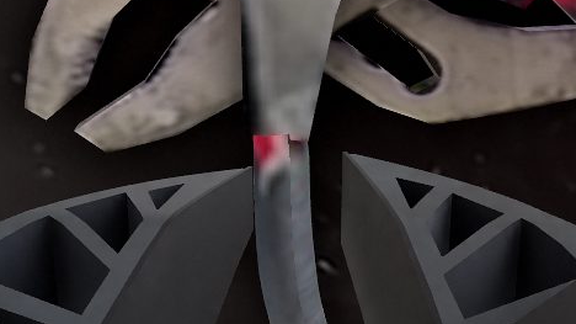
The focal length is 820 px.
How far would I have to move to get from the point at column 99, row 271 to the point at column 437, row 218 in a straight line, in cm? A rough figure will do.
~4 cm

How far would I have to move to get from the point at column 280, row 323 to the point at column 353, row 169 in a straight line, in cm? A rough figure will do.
~5 cm

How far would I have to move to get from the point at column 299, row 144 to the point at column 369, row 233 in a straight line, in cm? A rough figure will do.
~4 cm

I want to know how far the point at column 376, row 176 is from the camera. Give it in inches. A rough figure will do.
~4 in

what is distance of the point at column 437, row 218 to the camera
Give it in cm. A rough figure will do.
~10 cm

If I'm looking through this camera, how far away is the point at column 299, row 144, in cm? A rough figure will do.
~15 cm

